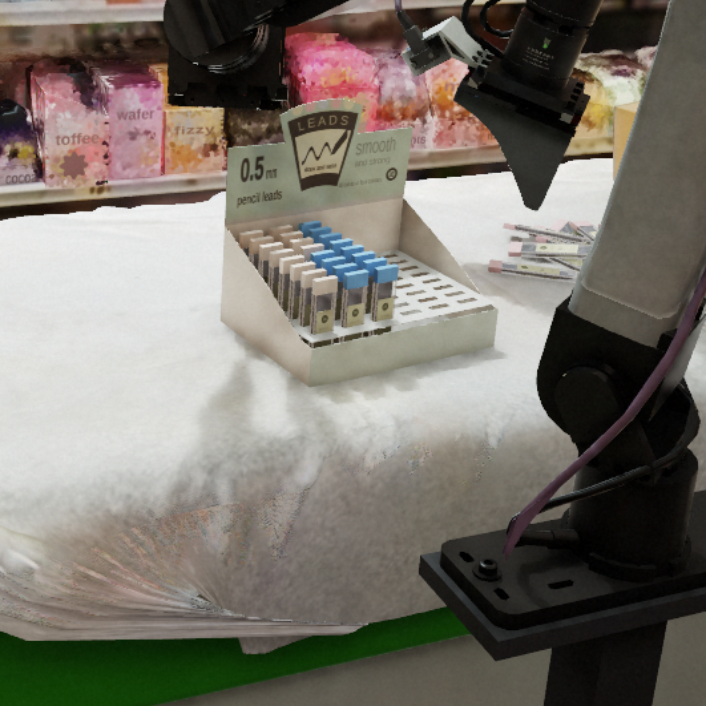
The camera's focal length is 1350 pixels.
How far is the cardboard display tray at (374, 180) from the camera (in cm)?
102.1
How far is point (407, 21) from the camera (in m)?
1.118
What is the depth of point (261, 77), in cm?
88.7
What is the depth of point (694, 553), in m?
0.744
